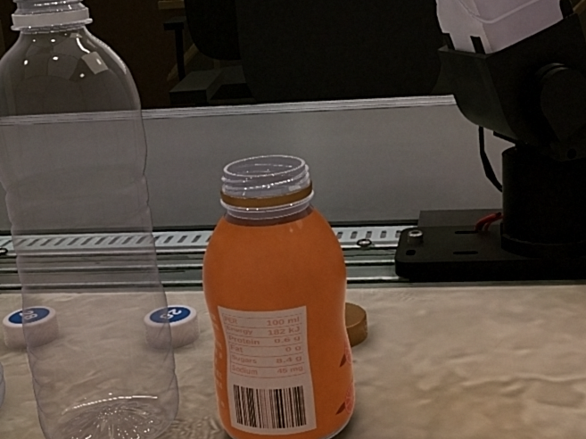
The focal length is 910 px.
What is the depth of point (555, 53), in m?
0.524
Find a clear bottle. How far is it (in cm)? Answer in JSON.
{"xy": [84, 349], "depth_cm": 38.1}
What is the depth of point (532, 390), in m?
0.431
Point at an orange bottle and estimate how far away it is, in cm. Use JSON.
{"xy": [263, 335], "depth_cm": 37.4}
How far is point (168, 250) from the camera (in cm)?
66.8
